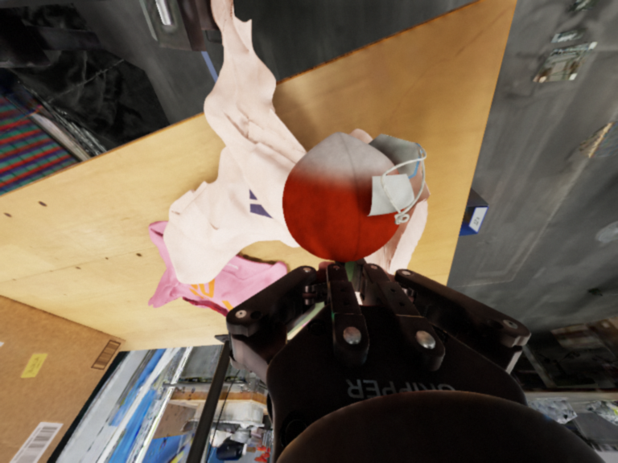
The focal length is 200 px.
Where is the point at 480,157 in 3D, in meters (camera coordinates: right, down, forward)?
(0.929, -0.402, 1.075)

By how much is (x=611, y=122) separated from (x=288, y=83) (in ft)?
5.51

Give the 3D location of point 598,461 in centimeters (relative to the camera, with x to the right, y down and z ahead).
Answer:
(4.7, 3.7, 3.2)

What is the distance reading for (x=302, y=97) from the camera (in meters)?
0.18

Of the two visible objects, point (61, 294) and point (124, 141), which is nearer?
point (61, 294)

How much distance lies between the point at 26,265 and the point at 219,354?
95.5 centimetres

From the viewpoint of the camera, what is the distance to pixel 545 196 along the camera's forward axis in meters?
1.22

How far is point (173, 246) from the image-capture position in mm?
264

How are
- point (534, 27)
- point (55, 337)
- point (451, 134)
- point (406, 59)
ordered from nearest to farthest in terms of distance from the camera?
point (406, 59)
point (451, 134)
point (55, 337)
point (534, 27)

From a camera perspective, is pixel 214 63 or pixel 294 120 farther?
pixel 214 63

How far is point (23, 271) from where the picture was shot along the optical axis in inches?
16.07

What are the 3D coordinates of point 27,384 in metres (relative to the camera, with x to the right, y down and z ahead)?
(-0.682, 0.372, 0.482)

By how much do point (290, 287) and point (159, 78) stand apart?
1.26 metres

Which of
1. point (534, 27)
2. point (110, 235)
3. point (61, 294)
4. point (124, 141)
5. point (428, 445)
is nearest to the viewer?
point (428, 445)

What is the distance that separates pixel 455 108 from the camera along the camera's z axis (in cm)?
18.1

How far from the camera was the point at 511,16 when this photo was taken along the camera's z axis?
142 millimetres

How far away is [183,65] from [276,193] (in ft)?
3.62

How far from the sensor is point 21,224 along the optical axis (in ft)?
1.03

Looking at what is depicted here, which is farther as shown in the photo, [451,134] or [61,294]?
[61,294]

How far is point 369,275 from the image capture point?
11.6cm

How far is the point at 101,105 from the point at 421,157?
1.40 meters

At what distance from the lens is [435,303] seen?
10.3cm

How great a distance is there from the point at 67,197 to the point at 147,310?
1.175 ft
